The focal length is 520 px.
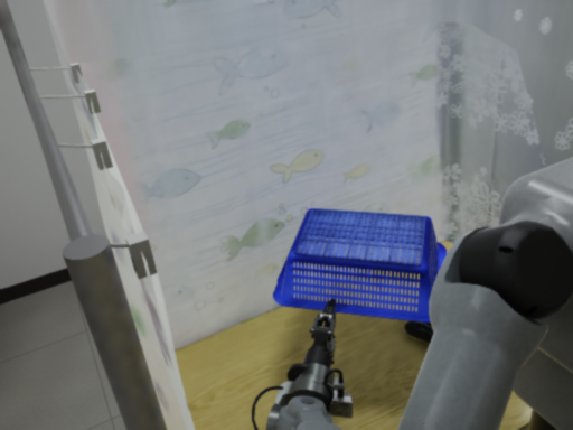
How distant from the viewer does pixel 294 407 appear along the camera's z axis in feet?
2.634

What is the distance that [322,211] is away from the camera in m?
1.189

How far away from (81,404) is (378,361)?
4.812ft

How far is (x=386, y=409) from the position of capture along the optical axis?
1.109 meters

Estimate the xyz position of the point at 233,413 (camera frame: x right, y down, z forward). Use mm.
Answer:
(-116, 434, 1133)

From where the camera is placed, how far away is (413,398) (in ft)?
1.701

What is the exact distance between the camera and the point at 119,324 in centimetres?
28.9

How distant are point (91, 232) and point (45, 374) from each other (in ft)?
7.590

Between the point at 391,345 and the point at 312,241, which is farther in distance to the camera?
the point at 391,345

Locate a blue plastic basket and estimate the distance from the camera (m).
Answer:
(428,269), 0.994 m

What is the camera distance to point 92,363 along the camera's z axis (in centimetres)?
233.7

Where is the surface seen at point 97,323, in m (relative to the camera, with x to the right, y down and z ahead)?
(-0.103, 0.059, 0.284)

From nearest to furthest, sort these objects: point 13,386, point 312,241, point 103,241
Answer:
1. point 103,241
2. point 312,241
3. point 13,386

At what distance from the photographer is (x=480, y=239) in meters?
0.559

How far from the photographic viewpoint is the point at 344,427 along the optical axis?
1.080 meters

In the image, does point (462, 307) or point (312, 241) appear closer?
point (462, 307)

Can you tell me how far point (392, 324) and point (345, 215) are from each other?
354 mm

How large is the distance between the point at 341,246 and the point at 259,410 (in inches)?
16.03
